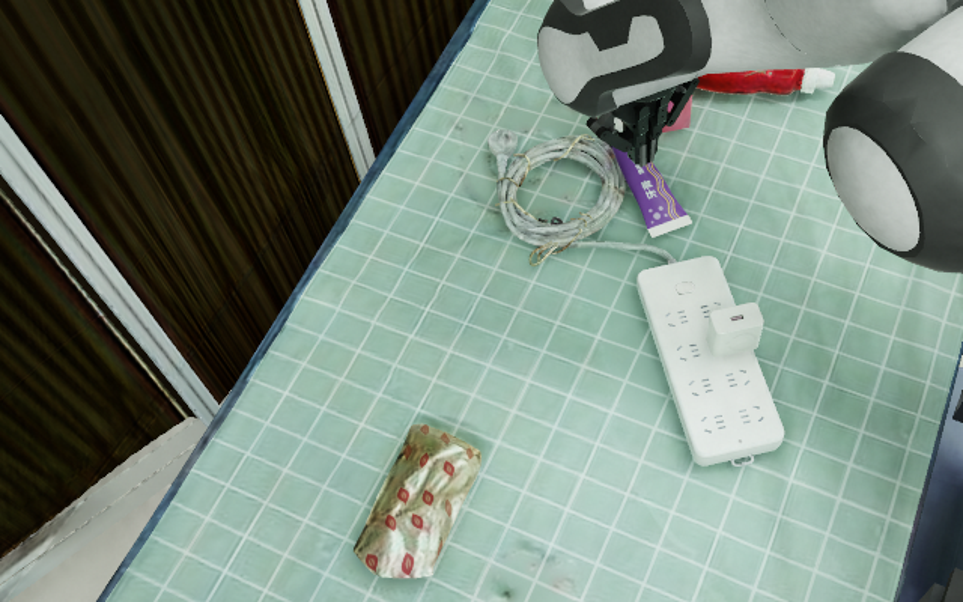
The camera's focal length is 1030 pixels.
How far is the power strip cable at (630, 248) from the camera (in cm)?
118.0
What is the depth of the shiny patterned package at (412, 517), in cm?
106.3
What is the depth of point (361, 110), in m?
1.779
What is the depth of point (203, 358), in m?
1.691
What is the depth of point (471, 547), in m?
1.034
